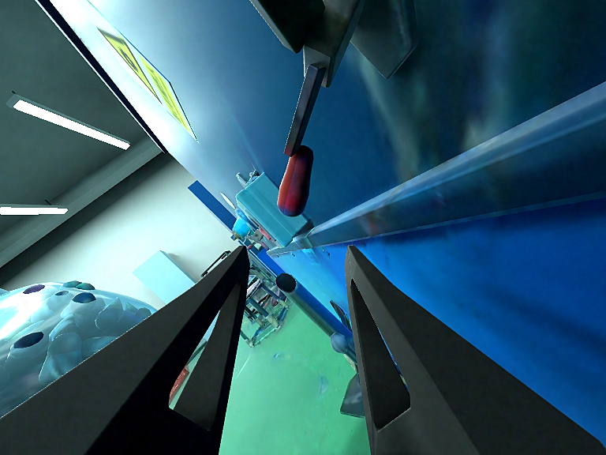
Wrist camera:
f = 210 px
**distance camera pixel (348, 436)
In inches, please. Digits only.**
22.3

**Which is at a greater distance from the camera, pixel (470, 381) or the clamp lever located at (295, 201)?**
clamp lever located at (295, 201)

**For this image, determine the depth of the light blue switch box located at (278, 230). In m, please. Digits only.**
0.286

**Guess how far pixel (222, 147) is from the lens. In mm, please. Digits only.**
351

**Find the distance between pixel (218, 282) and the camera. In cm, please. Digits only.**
6.9

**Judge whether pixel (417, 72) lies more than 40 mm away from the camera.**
yes

